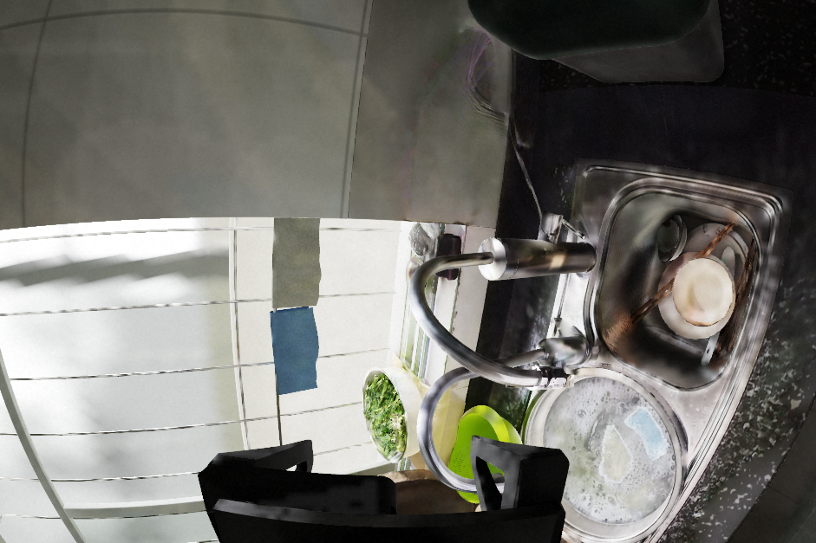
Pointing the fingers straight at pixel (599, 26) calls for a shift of 206 millimeters right and 347 millimeters up.
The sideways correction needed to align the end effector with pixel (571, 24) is 182 millimeters right.
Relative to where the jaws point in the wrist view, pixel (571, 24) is 355 millimeters up.
